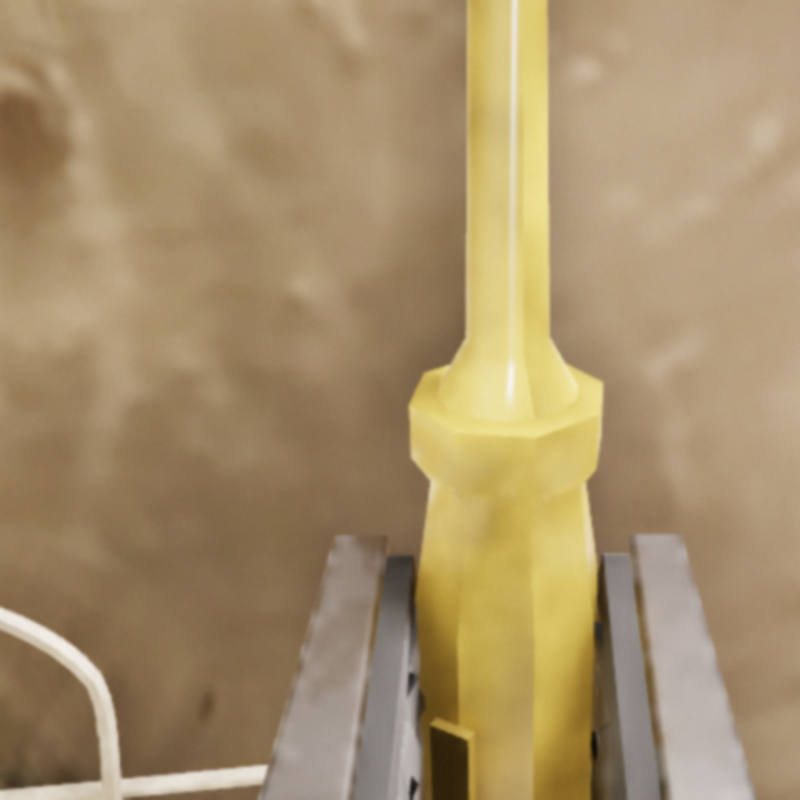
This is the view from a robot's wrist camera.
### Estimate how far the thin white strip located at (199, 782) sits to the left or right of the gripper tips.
left: 32 mm

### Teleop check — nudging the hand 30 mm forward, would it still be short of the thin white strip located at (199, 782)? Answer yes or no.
no

